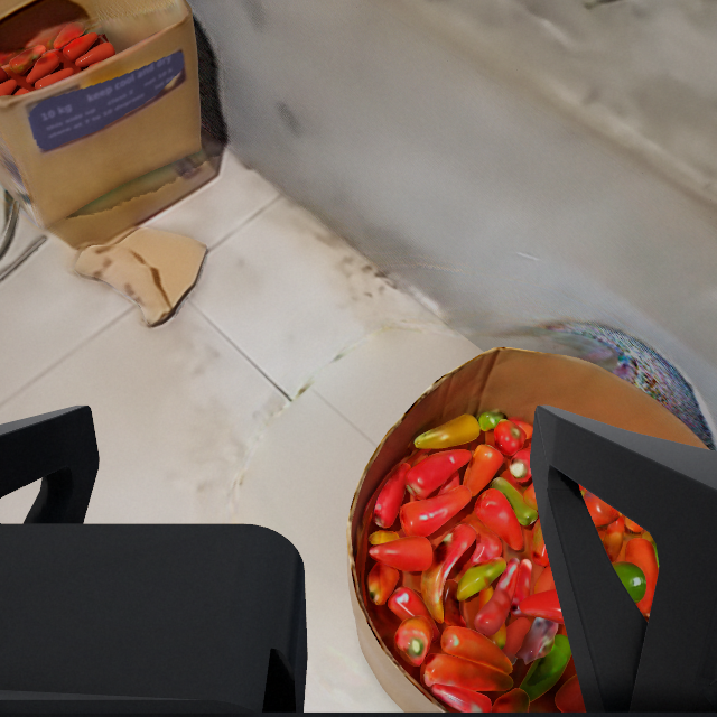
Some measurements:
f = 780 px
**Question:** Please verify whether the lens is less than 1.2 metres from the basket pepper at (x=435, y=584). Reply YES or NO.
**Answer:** YES

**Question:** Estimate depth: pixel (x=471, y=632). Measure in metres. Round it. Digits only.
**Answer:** 0.79

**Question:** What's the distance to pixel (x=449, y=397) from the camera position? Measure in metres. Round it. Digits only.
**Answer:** 0.86

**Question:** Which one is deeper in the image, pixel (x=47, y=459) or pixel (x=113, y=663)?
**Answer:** pixel (x=47, y=459)

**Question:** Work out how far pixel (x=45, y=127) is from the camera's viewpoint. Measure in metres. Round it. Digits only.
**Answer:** 1.01

